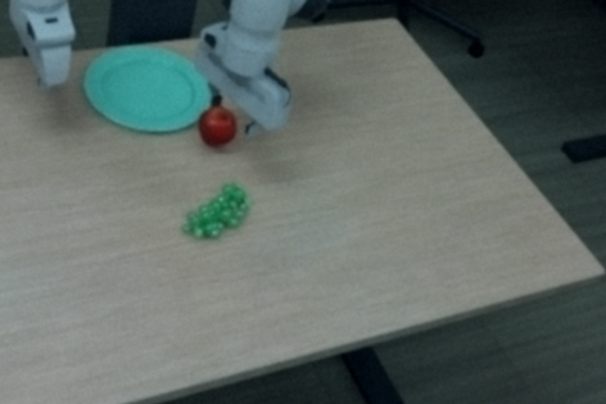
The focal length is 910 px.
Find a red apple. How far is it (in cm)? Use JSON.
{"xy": [215, 133], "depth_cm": 162.4}
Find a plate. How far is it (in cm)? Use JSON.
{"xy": [156, 103], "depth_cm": 172.4}
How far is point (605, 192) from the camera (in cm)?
285.1
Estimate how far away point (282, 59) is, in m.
1.914
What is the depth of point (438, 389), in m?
2.183
